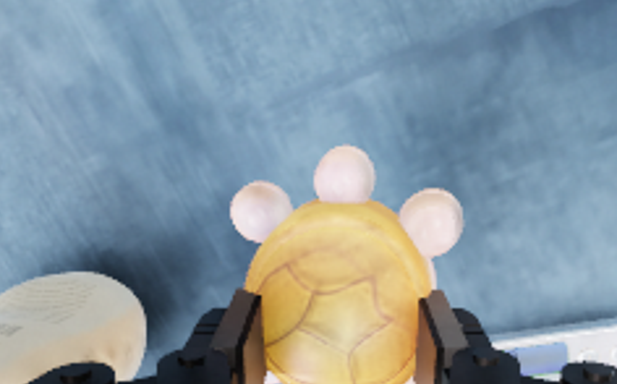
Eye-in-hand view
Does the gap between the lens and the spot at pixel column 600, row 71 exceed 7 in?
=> Yes
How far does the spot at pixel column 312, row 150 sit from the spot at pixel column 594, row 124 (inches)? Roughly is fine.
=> 4 in
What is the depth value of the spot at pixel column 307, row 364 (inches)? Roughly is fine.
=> 6 in
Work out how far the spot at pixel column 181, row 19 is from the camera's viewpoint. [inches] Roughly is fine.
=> 10 in
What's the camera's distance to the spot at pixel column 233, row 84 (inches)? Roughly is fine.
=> 10 in
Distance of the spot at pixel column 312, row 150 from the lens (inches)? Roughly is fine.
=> 10 in
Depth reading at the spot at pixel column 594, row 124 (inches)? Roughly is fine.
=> 9 in
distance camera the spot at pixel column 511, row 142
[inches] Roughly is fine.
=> 10 in
